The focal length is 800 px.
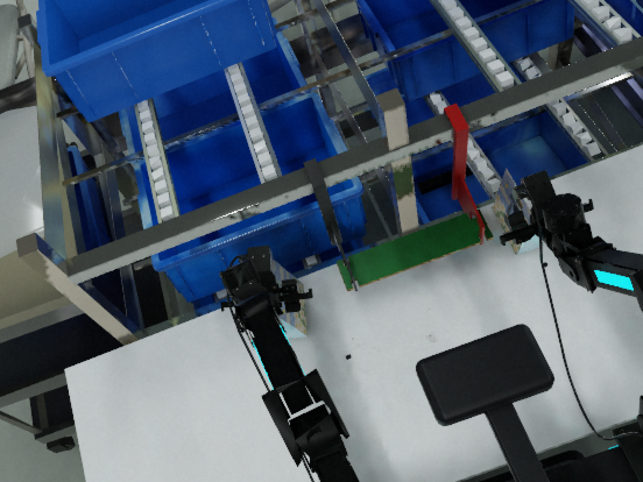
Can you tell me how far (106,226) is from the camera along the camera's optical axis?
2.184 meters

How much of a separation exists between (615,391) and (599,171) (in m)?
0.468

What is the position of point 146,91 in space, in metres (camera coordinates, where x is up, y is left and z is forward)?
(0.320, 0.375, 1.672)

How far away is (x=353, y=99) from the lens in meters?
2.855

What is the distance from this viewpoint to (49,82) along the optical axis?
1.855 m

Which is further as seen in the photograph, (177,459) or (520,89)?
(177,459)

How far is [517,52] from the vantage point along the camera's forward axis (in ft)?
6.778

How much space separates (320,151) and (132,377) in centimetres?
73.6

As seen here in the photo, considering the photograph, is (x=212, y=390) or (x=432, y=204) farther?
(x=432, y=204)

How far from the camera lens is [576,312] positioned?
1641 mm

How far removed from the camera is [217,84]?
2.245 metres

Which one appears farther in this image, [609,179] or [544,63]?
[544,63]

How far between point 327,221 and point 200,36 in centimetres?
45.9

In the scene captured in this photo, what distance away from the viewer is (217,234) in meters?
1.945

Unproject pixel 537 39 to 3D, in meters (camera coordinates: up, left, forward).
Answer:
(0.505, -0.534, 2.051)

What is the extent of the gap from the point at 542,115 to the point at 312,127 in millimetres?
750

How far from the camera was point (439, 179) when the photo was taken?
7.823 ft

